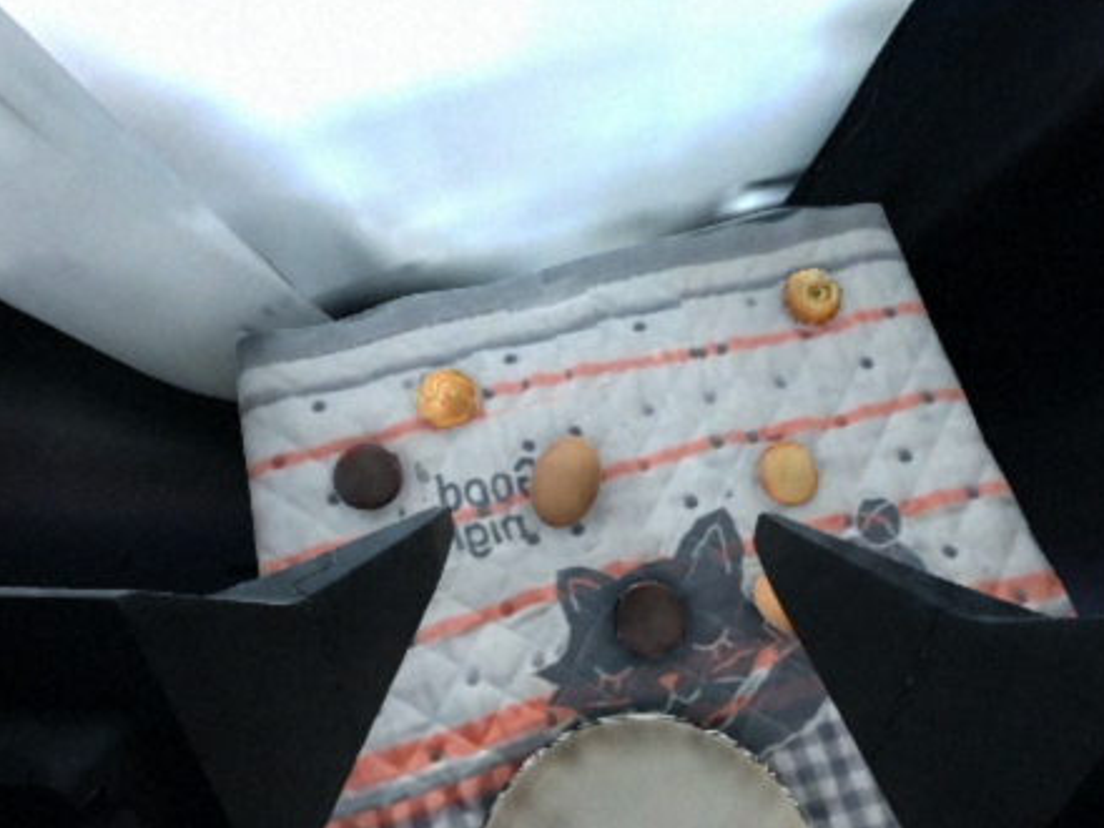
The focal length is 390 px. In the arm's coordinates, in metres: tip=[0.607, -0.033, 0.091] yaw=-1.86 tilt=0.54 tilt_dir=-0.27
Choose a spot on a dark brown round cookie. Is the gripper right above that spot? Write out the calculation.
Dark brown round cookie: at (372, 480)
Spot straight below the gripper: (589, 529)
Offset right in the image ≈ -0.145 m
Offset up in the image ≈ 0.028 m
Image right, in the arm's axes = (cos(yaw), sin(yaw)) = (cos(-1.86), sin(-1.86)) = (-0.285, -0.958)
Image up, in the arm's axes = (-sin(yaw), cos(yaw)) = (0.958, -0.285)
Move = offset right × image right + offset up × image up = -0.145 × (-0.285, -0.958) + 0.028 × (0.958, -0.285) = (0.068, 0.131) m
Target = tip + move = (0.607, -0.033) + (0.068, 0.131) = (0.675, 0.098) m
Length of the move = √(0.068² + 0.131²) = 0.148 m
Lined up (within 0.02 m)? 0.148 ≥ 0.02, so no
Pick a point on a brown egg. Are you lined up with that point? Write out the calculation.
Brown egg: at (575, 483)
Spot straight below the gripper: (589, 529)
Offset right in the image ≈ -0.010 m
Offset up in the image ≈ 0.025 m
Image right, in the arm's axes = (cos(yaw), sin(yaw)) = (cos(-1.86), sin(-1.86)) = (-0.285, -0.958)
Image up, in the arm's axes = (-sin(yaw), cos(yaw)) = (0.958, -0.285)
Move = offset right × image right + offset up × image up = -0.010 × (-0.285, -0.958) + 0.025 × (0.958, -0.285) = (0.027, 0.002) m
Target = tip + move = (0.607, -0.033) + (0.027, 0.002) = (0.634, -0.031) m
Length of the move = √(0.027² + 0.002²) = 0.027 m
Lined up (within 0.02 m)? 0.027 ≥ 0.02, so no
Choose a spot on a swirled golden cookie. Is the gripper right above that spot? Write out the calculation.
Swirled golden cookie: at (447, 395)
Spot straight below the gripper: (589, 529)
Offset right in the image ≈ -0.099 m
Offset up in the image ≈ 0.087 m
Image right, in the arm's axes = (cos(yaw), sin(yaw)) = (cos(-1.86), sin(-1.86)) = (-0.285, -0.958)
Image up, in the arm's axes = (-sin(yaw), cos(yaw)) = (0.958, -0.285)
Move = offset right × image right + offset up × image up = -0.099 × (-0.285, -0.958) + 0.087 × (0.958, -0.285) = (0.112, 0.070) m
Target = tip + move = (0.607, -0.033) + (0.112, 0.070) = (0.719, 0.037) m
Length of the move = √(0.112² + 0.070²) = 0.132 m
Lined up (within 0.02 m)? 0.132 ≥ 0.02, so no
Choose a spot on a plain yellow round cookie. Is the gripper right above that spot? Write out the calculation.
Plain yellow round cookie: at (796, 475)
Spot straight below the gripper: (589, 529)
Offset right in the image ≈ 0.136 m
Offset up in the image ≈ 0.038 m
Image right, in the arm's axes = (cos(yaw), sin(yaw)) = (cos(-1.86), sin(-1.86)) = (-0.285, -0.958)
Image up, in the arm's axes = (-sin(yaw), cos(yaw)) = (0.958, -0.285)
Move = offset right × image right + offset up × image up = 0.136 × (-0.285, -0.958) + 0.038 × (0.958, -0.285) = (-0.002, -0.141) m
Target = tip + move = (0.607, -0.033) + (-0.002, -0.141) = (0.605, -0.174) m
Length of the move = √((-0.002)² + (-0.141)²) = 0.141 m
Lined up (within 0.02 m)? 0.141 ≥ 0.02, so no
